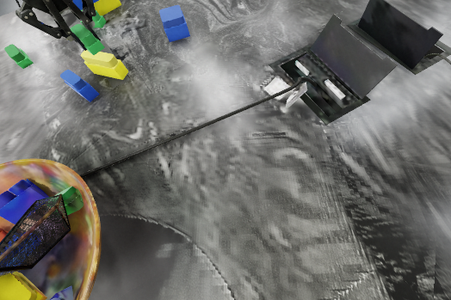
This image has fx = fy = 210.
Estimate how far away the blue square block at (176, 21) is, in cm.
58.2
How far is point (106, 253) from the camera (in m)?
0.379
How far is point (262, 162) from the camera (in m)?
0.429
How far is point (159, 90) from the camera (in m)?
0.527
